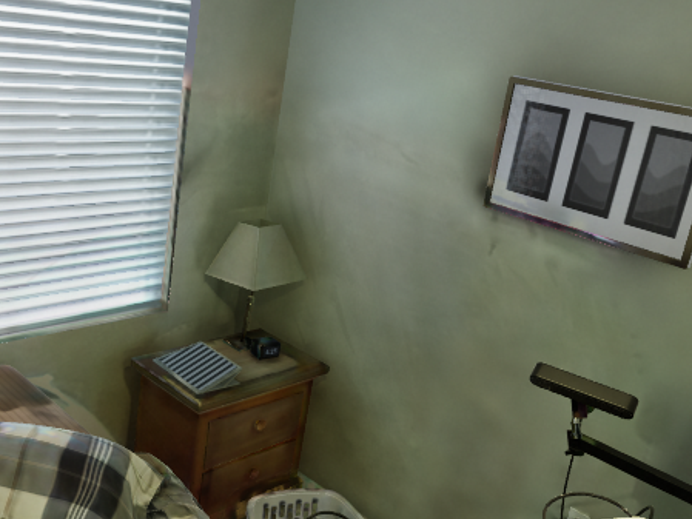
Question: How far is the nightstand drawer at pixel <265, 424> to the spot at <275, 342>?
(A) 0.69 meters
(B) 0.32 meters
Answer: B

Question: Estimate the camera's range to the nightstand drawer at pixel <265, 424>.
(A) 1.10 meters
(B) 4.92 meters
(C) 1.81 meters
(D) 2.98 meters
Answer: D

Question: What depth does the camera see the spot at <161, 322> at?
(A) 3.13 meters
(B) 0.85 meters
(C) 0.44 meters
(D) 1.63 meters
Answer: A

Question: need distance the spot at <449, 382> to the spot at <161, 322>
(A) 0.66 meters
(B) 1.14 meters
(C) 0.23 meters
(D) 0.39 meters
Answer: B

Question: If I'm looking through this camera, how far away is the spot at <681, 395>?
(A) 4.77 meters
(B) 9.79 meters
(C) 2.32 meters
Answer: C

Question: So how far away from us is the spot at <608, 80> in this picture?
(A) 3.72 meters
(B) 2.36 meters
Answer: B

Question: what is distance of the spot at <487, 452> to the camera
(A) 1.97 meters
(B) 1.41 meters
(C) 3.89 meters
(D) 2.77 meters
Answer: D

